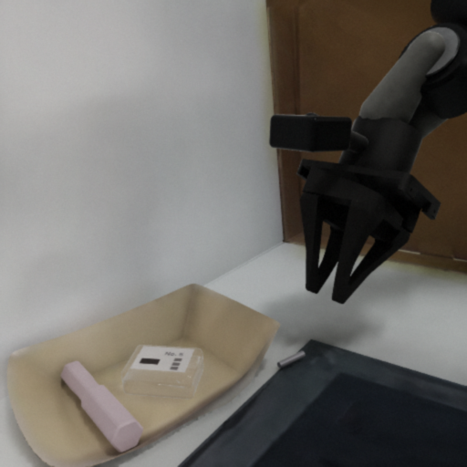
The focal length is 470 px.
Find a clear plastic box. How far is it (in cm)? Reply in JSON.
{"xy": [177, 364], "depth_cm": 36.2}
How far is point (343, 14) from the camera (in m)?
0.594
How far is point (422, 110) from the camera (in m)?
0.382
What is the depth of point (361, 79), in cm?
60.2
